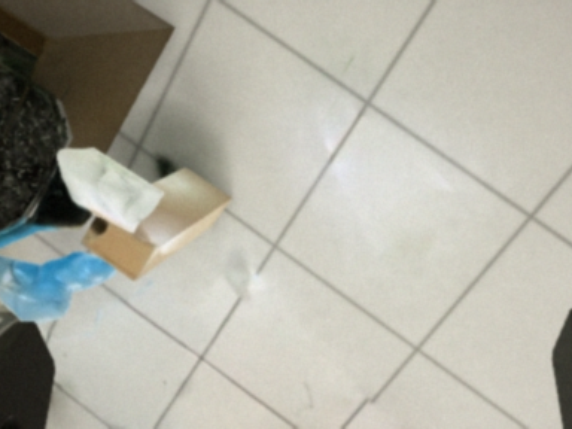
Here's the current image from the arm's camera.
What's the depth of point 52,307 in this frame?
1076 millimeters

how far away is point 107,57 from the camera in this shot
908 millimeters

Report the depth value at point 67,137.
786 millimeters

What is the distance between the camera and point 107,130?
1082 millimeters

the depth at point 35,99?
795 millimeters

